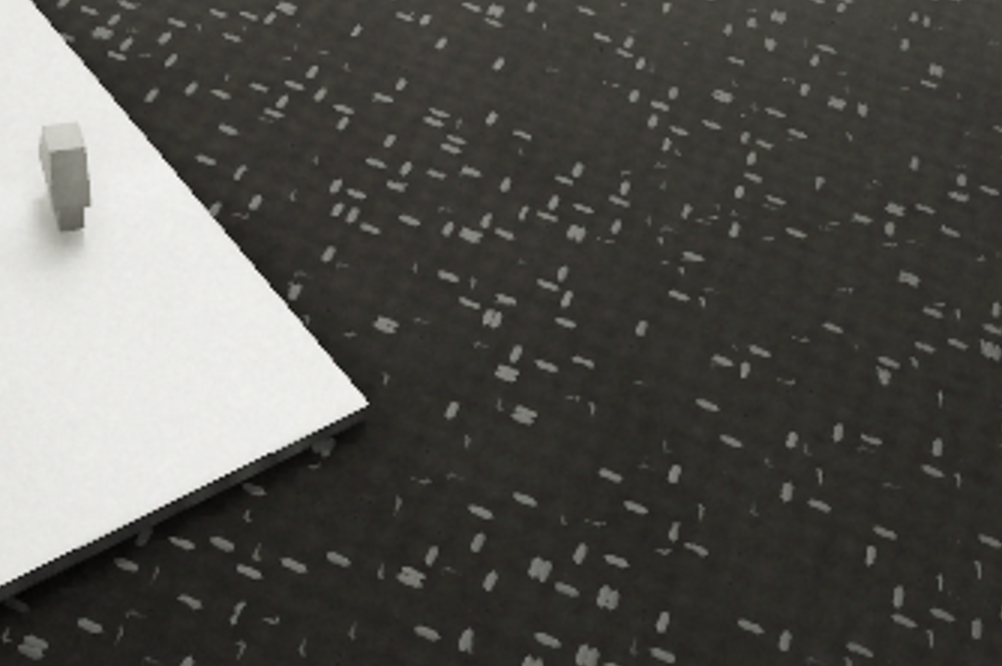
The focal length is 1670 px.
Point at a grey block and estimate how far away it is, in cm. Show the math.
Location: (67, 175)
Edges: (59, 123), (71, 230)
Size in the image = √((71 - 59)² + (230 - 123)²) = 108 px
Actual size ≈ 2.9 cm
Distance = focal length · actual size / size in the image = 1670 · 2.9 / 108 = 44.8 cm
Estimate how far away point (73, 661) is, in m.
0.36
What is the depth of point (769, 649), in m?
0.38
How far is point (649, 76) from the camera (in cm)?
52.3
